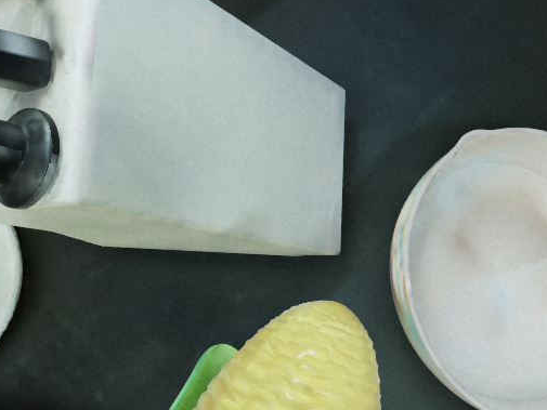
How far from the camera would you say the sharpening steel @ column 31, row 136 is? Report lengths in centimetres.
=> 12.7 cm
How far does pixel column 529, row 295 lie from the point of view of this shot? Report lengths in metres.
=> 0.251 m
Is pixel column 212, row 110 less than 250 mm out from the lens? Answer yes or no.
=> yes
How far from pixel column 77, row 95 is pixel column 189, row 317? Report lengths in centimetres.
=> 14.8 cm
